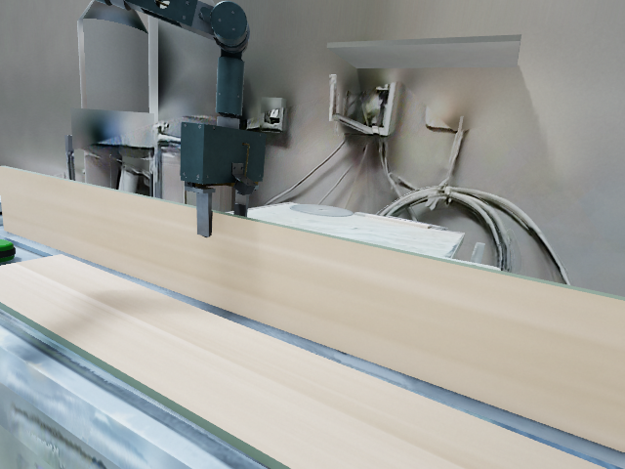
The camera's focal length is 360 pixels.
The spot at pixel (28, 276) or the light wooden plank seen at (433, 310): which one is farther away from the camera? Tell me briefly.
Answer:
The spot at pixel (28, 276) is farther.
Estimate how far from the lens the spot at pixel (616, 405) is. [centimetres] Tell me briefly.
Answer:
Around 37.0 cm.
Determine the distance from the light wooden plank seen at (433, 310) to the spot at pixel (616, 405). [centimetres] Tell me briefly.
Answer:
Estimated: 19.7 cm.
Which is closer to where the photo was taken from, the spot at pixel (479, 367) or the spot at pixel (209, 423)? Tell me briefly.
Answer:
I'd say the spot at pixel (209, 423).
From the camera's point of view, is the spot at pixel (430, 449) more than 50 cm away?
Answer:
No
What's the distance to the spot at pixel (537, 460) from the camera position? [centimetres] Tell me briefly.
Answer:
The spot at pixel (537, 460) sits about 33.9 cm away.
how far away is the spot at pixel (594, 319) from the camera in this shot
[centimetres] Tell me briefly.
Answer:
Depth: 36.7 cm.
